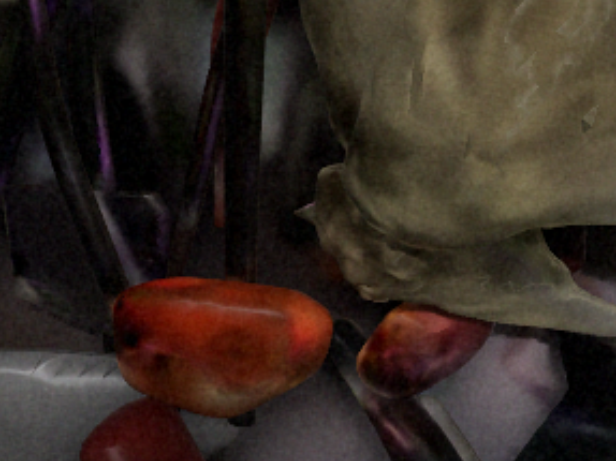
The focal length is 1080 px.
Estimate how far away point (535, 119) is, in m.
0.102
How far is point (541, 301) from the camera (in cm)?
13.5
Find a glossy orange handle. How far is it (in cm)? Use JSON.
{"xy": [183, 326], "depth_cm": 12.9}
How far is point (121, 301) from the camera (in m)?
0.132
